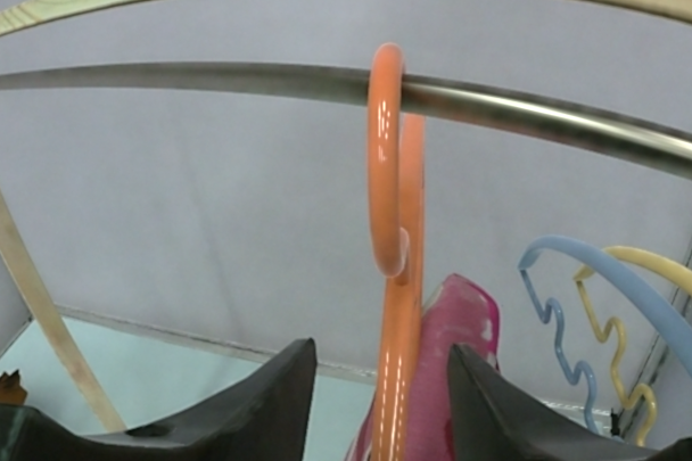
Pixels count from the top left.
Distance from the fingertips to the surface at (x=305, y=82): 2.8 inches.
